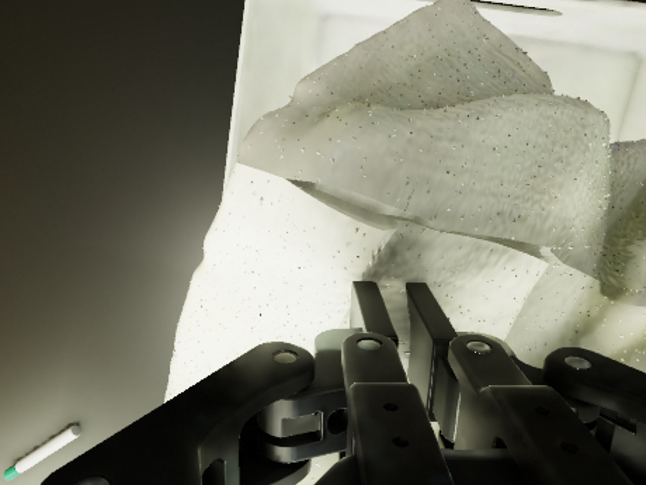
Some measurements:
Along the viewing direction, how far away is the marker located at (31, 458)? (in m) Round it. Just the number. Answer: 0.76
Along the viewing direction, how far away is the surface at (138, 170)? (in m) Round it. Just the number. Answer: 0.62
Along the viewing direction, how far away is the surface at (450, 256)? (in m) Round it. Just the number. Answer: 0.17
